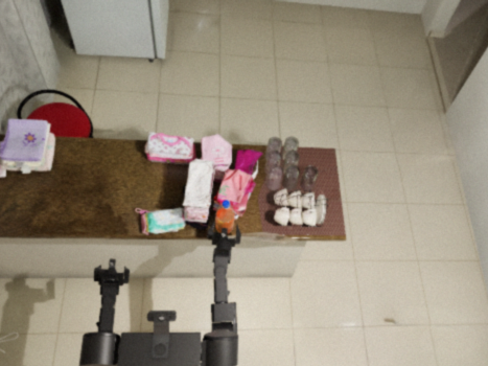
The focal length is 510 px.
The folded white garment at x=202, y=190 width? About 0.11 metres across.
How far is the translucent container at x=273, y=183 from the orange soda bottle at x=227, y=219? approx 0.35 metres
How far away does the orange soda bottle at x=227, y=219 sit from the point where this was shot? Maybe 2.22 metres.
